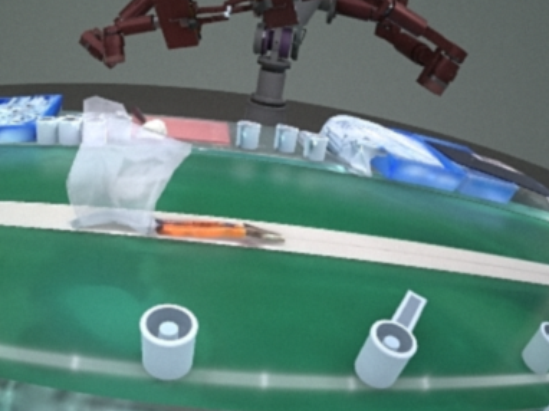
Q: What distance is the spot at pixel (x=354, y=132) from the camera at? Reply in plain English.
A: Somewhere near 0.989 meters.
Q: How far does the clear plastic bag at pixel (x=98, y=190) lie from the point of view of this shot? Reply in plain English.
A: 0.512 meters or so.
Q: Estimate the true distance between the plastic shell at pixel (x=384, y=352) and the blue container at pixel (x=482, y=187). Reply in plain English.
A: ~0.829 meters
